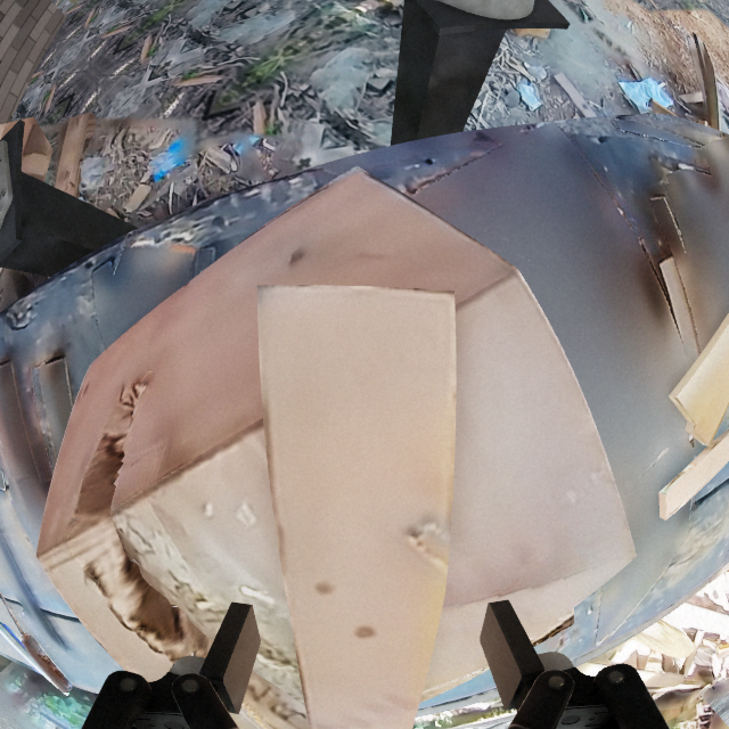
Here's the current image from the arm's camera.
Prompt: Can you estimate how far the long narrow lath at x=669, y=499 is from the surface at x=193, y=541?
Options: 244 mm | 451 mm | 132 mm | 833 mm
Response: 451 mm

Prompt: Is the long narrow lath at x=669, y=499 nearer the camera than the surface at x=352, y=353 is?
Options: Yes | No
Response: No

Prompt: Estimate how far the surface at x=588, y=457 lies from the surface at x=383, y=376 in the physical scene.
Options: 99 mm | 202 mm
Response: 99 mm

